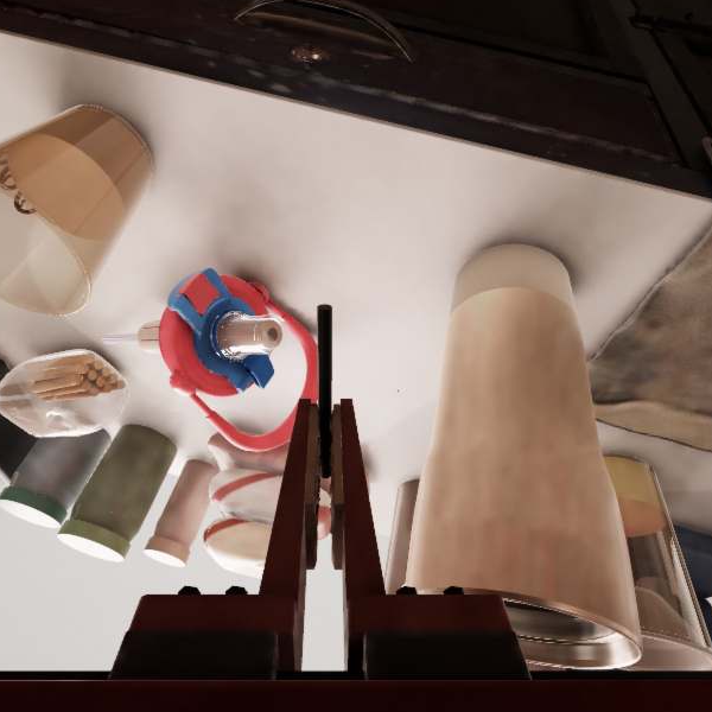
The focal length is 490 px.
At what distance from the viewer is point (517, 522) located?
0.182m

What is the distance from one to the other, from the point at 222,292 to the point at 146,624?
27.1 cm

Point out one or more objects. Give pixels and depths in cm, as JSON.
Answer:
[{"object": "drawer", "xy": [335, 55], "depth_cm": 29.5}, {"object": "beige tumbler", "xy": [532, 523], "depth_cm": 18.1}, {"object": "clear cylinder", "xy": [228, 339], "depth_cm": 32.1}, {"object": "cup", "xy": [72, 171], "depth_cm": 23.6}]

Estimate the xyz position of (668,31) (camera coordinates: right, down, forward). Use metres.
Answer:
(0.276, -0.288, 0.432)

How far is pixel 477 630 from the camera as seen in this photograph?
78mm

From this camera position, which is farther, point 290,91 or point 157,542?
point 157,542

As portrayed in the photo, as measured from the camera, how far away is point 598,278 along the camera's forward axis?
305 mm

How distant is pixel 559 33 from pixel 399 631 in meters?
0.503

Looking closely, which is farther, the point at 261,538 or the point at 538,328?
the point at 261,538

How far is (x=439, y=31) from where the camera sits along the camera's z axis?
1.156 feet

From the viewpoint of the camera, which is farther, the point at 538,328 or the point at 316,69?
the point at 316,69

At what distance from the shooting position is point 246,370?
35.2 centimetres

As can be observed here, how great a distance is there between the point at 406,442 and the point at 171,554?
312 millimetres

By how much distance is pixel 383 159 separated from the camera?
0.887 feet

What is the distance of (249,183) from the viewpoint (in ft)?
0.980

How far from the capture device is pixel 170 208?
32.6 centimetres

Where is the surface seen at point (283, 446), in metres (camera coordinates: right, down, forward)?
(-0.080, 0.097, 0.528)

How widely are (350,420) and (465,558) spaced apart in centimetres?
8.2
